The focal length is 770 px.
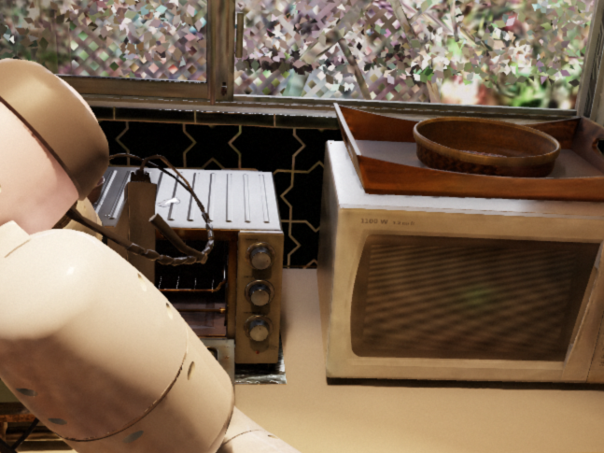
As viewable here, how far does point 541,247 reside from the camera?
113.1 cm

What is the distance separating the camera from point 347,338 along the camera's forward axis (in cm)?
117.5

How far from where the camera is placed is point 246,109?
155.7 centimetres

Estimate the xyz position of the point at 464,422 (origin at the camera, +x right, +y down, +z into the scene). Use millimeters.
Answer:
(246, 297, 1144)

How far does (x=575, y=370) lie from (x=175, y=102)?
3.001 ft

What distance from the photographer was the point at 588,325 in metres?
1.160

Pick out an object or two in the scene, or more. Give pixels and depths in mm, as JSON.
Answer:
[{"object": "wooden tray", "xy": [583, 166], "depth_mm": 1370}, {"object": "white microwave", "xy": [556, 275], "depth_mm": 1145}]

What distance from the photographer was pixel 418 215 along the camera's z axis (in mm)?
1110

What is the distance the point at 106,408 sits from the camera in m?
0.468

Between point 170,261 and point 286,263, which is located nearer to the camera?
point 170,261

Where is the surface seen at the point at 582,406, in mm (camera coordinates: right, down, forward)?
(448, 288, 1195)

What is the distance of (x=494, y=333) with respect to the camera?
117.9 centimetres

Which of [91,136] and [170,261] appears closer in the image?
[91,136]

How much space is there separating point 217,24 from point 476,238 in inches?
28.00

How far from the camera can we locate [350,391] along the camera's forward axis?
47.68 inches

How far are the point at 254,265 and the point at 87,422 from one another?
2.189 feet

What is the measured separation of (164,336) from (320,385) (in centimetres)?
77.0

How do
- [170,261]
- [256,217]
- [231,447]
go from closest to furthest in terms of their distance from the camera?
[231,447] → [170,261] → [256,217]
